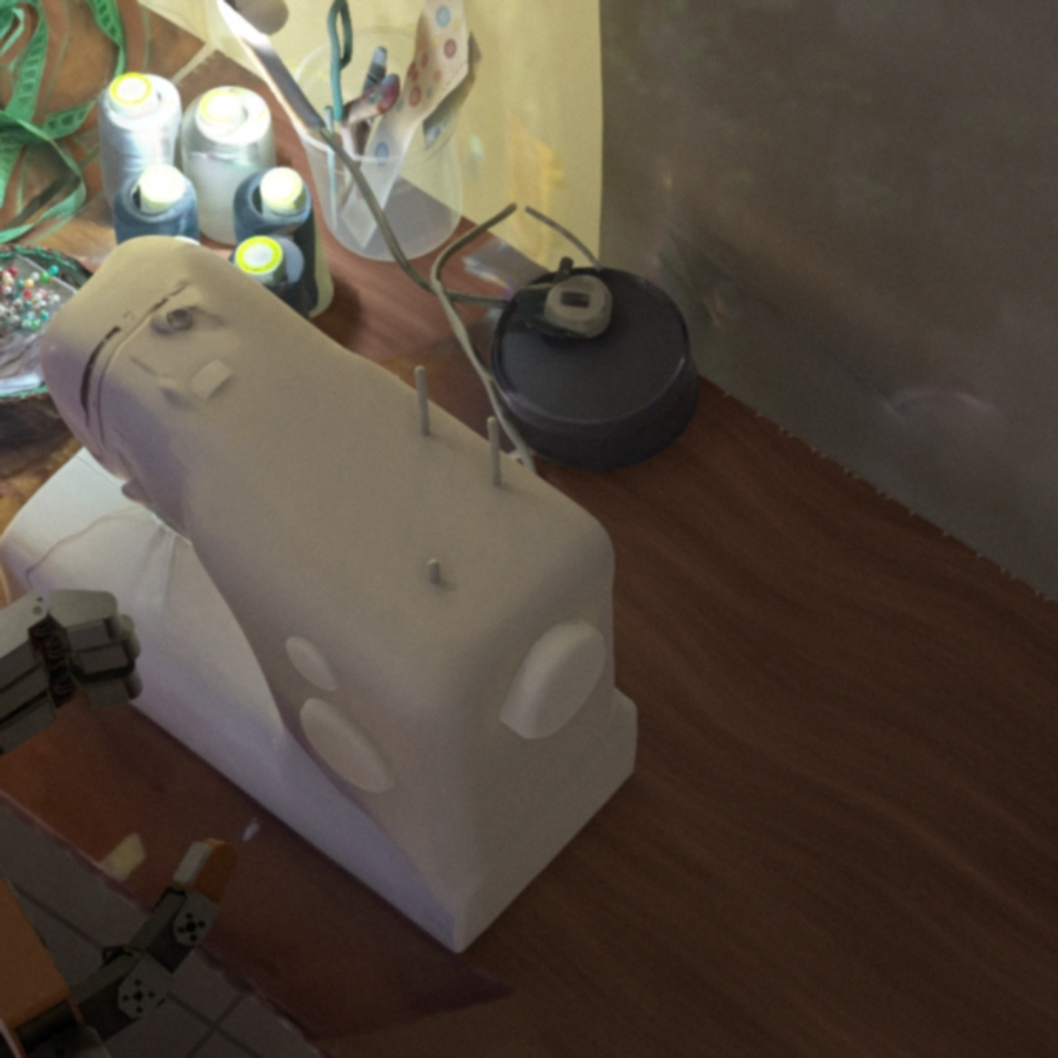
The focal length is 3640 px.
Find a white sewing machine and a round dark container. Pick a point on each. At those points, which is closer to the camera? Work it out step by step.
White sewing machine: pixel (372, 580), depth ≈ 188.2 cm
Round dark container: pixel (633, 448), depth ≈ 224.6 cm
Compare the depths: 188.2 < 224.6
Answer: white sewing machine
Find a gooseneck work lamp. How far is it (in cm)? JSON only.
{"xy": [248, 28], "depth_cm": 218.6}
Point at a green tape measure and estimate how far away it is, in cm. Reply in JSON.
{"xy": [32, 59], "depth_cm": 243.6}
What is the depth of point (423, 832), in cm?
197.9
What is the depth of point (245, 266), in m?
2.207
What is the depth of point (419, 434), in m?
1.931
